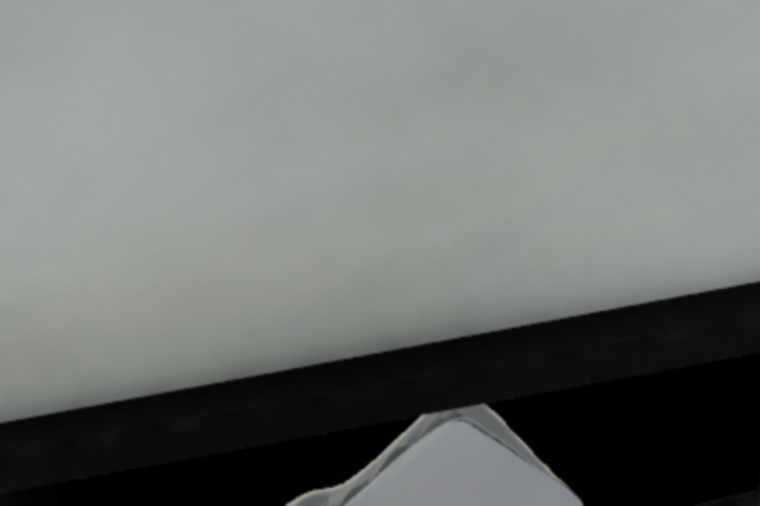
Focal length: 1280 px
**Question:** Sideways adjustment for the point at (x=43, y=129)?
**Answer:** Left: 0.041 m

**Question:** How far should the hand move laterally to line up with the point at (x=391, y=416)?
**Answer:** Right: 0.015 m

**Question:** How far is it, along the gripper's heading, from the fingertips to the point at (x=391, y=416)?
**Answer:** 0.157 m

